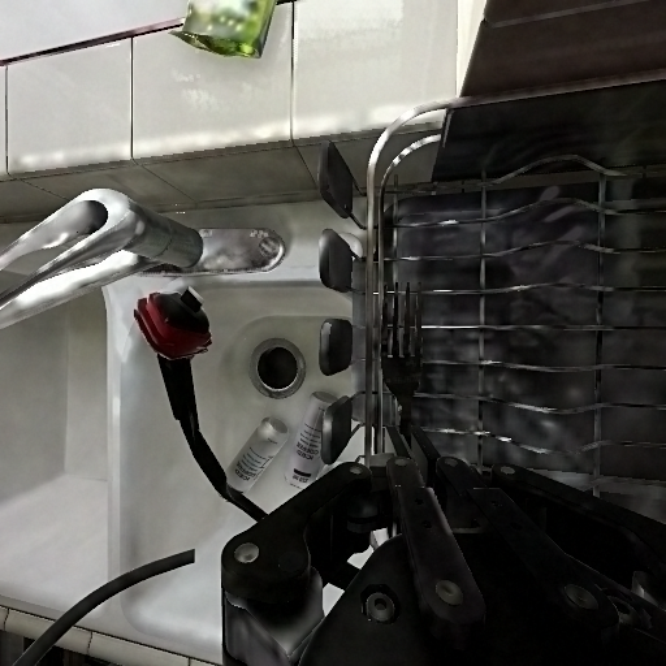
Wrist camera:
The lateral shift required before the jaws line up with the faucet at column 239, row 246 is 145 mm to the left.
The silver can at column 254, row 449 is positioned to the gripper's left.
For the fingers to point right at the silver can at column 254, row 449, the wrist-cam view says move down.
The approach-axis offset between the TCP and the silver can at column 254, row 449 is 329 mm.
